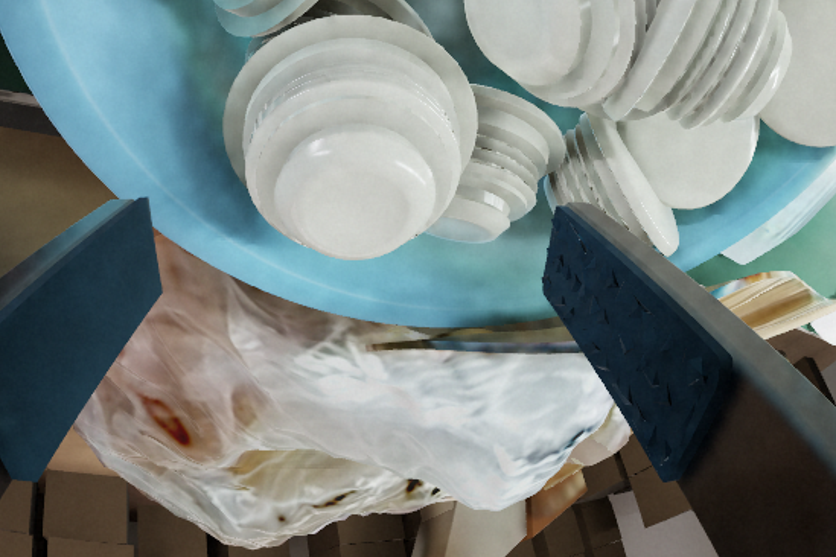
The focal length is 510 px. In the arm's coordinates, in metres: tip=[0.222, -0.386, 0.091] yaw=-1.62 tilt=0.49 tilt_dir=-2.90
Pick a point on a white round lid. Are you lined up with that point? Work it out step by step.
White round lid: at (335, 166)
Where the gripper would land: (319, 90)
Gap right in the image ≈ 0.002 m
Gap up in the image ≈ -0.012 m
Image right, in the arm's axes = (cos(yaw), sin(yaw)) = (cos(-1.62), sin(-1.62)) = (-0.049, -0.999)
Image up, in the arm's axes = (-sin(yaw), cos(yaw)) = (0.999, -0.049)
Move = gap right × image right + gap up × image up = 0.002 × (-0.049, -0.999) + (-0.012) × (0.999, -0.049) = (-0.012, -0.001) m
Goal = tip + move = (0.222, -0.386) + (-0.012, -0.001) = (0.210, -0.387) m
Length of the move = √((-0.012)² + (-0.001)²) = 0.012 m
Lined up (within 0.02 m)? 0.012 < 0.02, so yes
